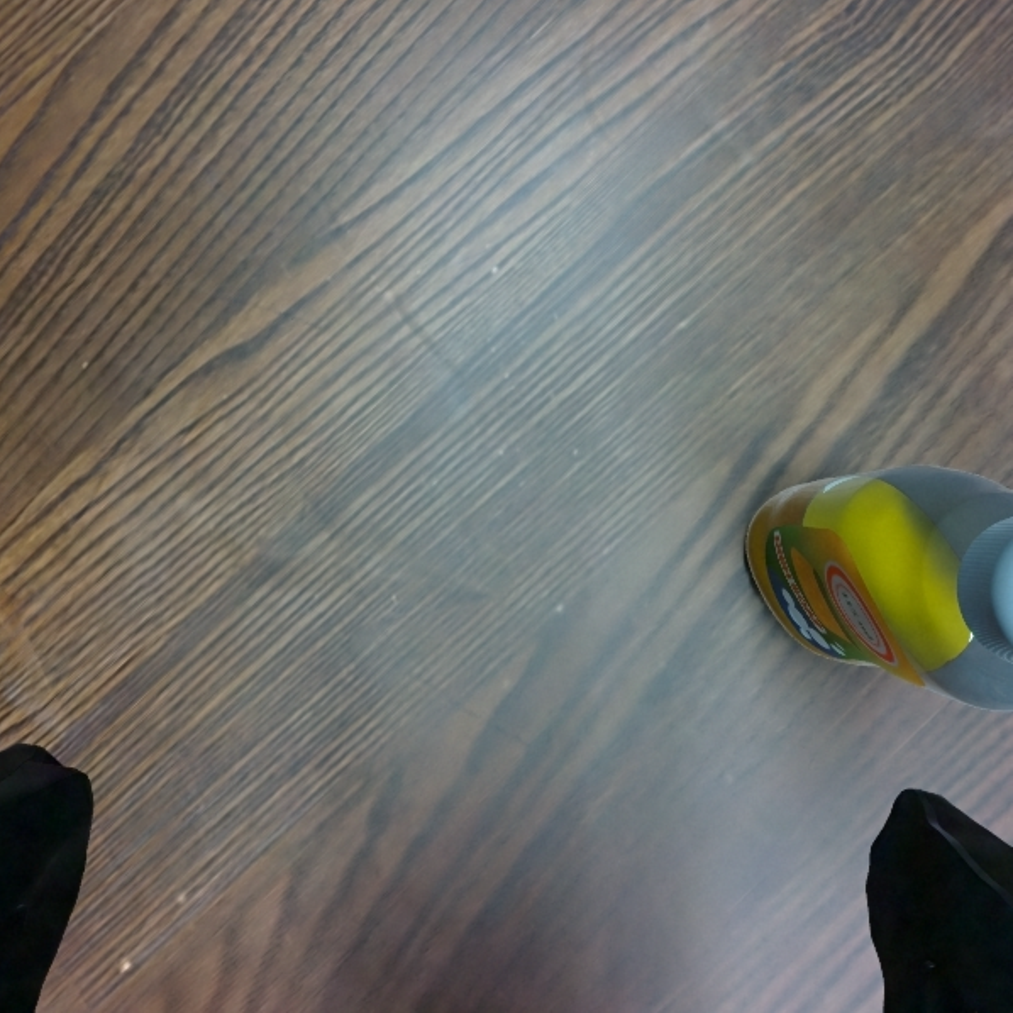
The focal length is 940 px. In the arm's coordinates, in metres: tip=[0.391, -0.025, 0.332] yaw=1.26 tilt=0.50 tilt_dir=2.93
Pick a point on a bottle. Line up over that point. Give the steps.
Bottle: pixel (885, 588)
Going straight down, the gripper lands at: (512, 616)
Error right in the image ≈ 0.085 m
Error up in the image ≈ 0.021 m
Image right, in the arm's axes = (cos(yaw), sin(yaw)) = (cos(1.26), sin(1.26)) = (0.306, 0.952)
Image up, in the arm's axes = (-sin(yaw), cos(yaw)) = (-0.952, 0.306)
Move = error right * image right + error up * image up = 0.085 * (0.306, 0.952) + 0.021 * (-0.952, 0.306) = (0.006, 0.087) m
New position = tip + move = (0.391, -0.025) + (0.006, 0.087) = (0.397, 0.062) m
Length of the move = sqrt(0.006^2 + 0.087^2) = 0.087 m
Lined up already (within 0.02 m)? 0.087 >= 0.02, so no
